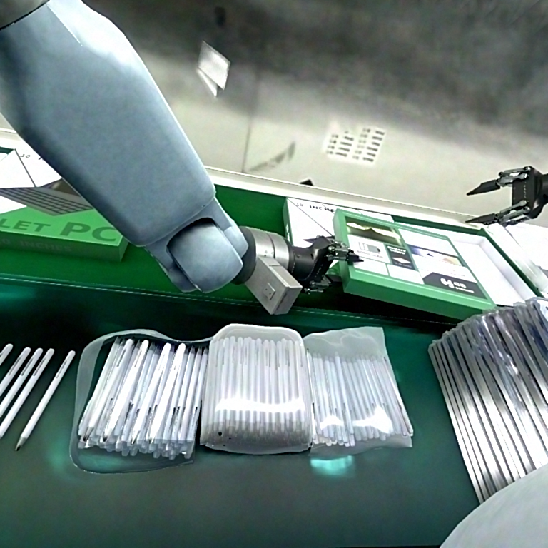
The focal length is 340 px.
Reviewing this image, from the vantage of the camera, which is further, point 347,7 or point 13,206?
point 347,7

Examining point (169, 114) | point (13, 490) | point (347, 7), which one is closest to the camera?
point (169, 114)

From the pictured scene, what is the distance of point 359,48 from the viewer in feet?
2.317

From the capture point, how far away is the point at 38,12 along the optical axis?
0.616 ft

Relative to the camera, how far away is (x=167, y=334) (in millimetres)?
504

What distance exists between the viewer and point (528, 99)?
31.15 inches

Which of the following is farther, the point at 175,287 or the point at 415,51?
the point at 415,51

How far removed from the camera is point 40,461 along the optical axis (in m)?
0.373

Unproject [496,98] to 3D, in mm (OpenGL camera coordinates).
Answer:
(512, 404, -785)

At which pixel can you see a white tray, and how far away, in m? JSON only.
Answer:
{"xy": [540, 282], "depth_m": 0.748}

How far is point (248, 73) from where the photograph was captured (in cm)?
72.4

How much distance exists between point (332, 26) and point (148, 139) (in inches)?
24.15

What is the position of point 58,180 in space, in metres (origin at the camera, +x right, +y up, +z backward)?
(-0.415, 0.179, -0.657)

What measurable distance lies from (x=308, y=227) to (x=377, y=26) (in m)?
0.420

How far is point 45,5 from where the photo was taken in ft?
0.620

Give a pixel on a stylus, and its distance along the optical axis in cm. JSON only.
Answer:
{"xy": [26, 433], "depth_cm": 38.0}

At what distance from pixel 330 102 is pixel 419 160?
0.284m

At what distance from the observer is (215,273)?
369 millimetres

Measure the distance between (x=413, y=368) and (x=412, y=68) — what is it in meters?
0.626

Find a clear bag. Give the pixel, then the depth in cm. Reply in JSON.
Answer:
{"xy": [258, 404], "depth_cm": 39.8}
